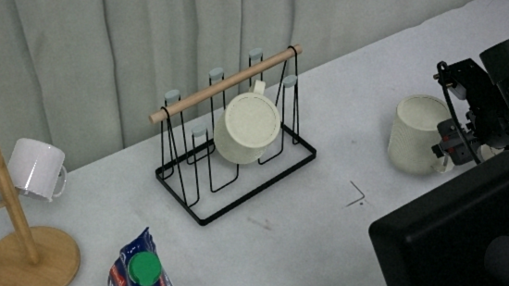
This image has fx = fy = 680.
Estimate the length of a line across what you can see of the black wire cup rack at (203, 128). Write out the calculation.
Real size ≈ 25.1 cm
Opposite edges: (155, 174), (297, 103)
Size in pixels = √((297 − 155)² + (174 − 103)²) = 159 px
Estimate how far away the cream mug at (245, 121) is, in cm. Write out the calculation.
Real size ≈ 8.1 cm
Opposite edges: (228, 104), (269, 145)
Size in pixels = √((269 − 228)² + (145 − 104)²) = 58 px
Depth = focal length × real size / size in pixels = 680 × 8.1 / 58 = 95.0 cm
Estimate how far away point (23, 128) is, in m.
1.00
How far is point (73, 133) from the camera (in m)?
1.06
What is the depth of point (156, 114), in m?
0.92
